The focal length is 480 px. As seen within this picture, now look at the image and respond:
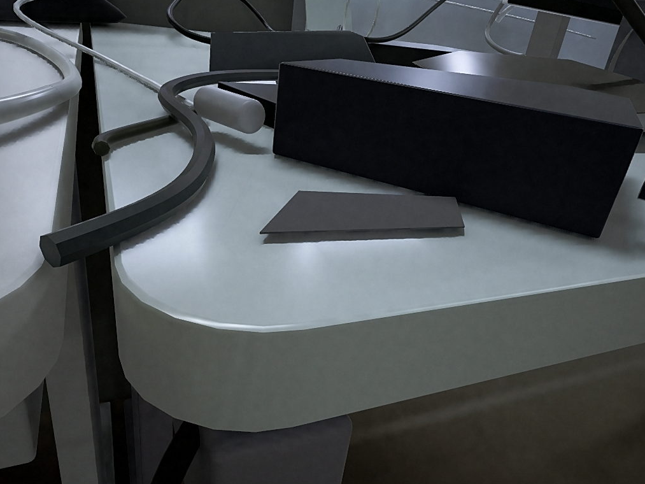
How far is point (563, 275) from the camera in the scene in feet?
0.388

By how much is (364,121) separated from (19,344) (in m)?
0.115

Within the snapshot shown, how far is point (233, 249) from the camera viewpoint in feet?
0.357

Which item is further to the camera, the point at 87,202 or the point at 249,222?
the point at 87,202

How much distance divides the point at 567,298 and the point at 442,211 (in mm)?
42

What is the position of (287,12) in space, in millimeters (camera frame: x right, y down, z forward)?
(-58, -378, 799)

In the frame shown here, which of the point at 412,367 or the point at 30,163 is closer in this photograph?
the point at 412,367

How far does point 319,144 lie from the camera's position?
0.557 feet

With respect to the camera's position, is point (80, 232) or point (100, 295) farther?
point (100, 295)

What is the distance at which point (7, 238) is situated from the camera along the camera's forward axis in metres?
0.101

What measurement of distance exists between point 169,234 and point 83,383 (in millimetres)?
358

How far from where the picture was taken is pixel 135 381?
0.098 meters

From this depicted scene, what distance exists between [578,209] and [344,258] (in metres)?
0.076

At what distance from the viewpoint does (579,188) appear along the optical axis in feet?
0.455

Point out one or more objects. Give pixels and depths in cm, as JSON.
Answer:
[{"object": "power brick", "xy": [470, 155], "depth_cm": 14.9}, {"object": "dark grey flat card", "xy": [332, 218], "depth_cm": 12.6}, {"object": "grey power cord", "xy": [30, 98], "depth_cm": 16.9}]

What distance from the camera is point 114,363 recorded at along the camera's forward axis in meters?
0.963

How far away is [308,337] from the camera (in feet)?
0.284

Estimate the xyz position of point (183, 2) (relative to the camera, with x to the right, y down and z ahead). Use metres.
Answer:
(-0.210, -0.362, 0.735)
